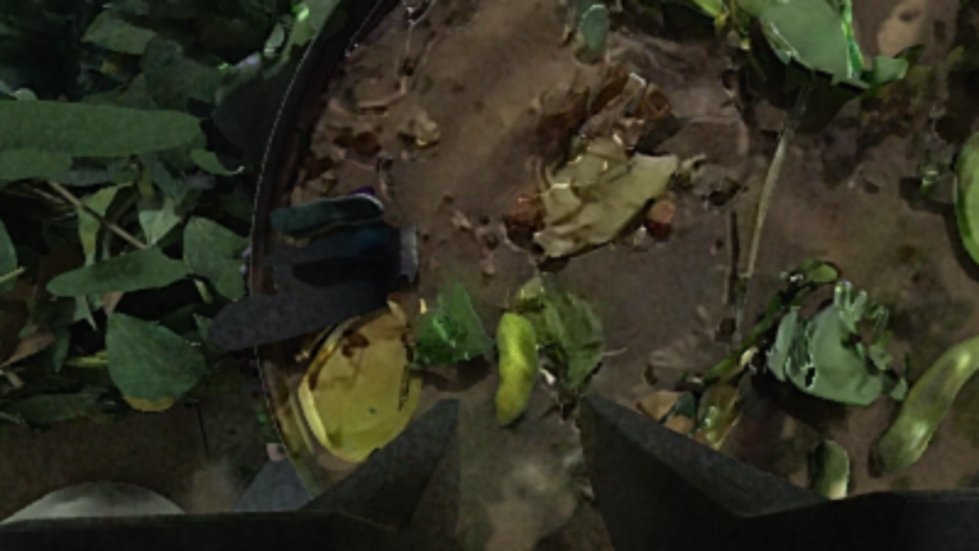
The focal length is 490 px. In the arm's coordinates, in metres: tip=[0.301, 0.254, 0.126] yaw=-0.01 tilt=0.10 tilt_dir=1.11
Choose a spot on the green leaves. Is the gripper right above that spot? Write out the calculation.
Green leaves: pixel (808, 351)
Spot straight below the gripper: (500, 365)
Error right in the image ≈ 0.094 m
Error up in the image ≈ 0.003 m
Image right, in the arm's axes = (cos(yaw), sin(yaw)) = (cos(-0.01), sin(-0.01)) = (1.000, -0.010)
Image up, in the arm's axes = (-sin(yaw), cos(yaw)) = (0.010, 1.000)
Move = error right × image right + error up × image up = 0.094 × (1.000, -0.010) + 0.003 × (0.010, 1.000) = (0.094, 0.002) m
New position = tip + move = (0.301, 0.254) + (0.094, 0.002) = (0.395, 0.256) m
Length of the move = √(0.094² + 0.002²) = 0.094 m
Lined up (within 0.02 m)? 0.094 ≥ 0.02, so no
